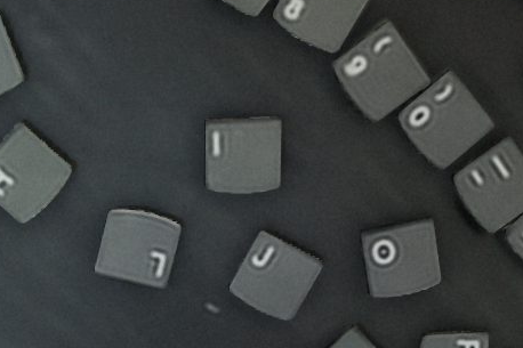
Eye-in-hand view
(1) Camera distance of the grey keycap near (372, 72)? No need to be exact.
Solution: 20 cm.
